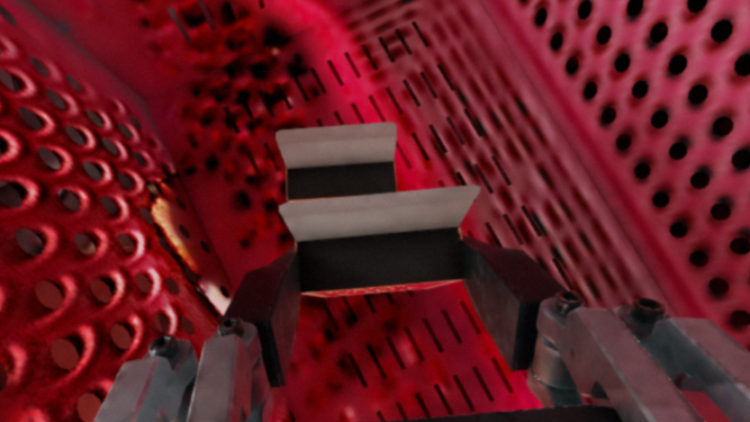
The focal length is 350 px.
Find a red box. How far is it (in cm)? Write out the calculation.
Pixel: (412, 253)
Edges: (294, 251), (461, 235)
Apparent size = √((461 - 294)² + (251 - 235)²) = 168 px
Physical size ≈ 6.0 cm
Depth = focal length × physical size / apparent size = 350 × 6.0 / 168 = 12.5 cm
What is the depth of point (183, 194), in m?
0.26
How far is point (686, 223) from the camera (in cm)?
22.4
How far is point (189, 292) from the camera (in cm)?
20.7
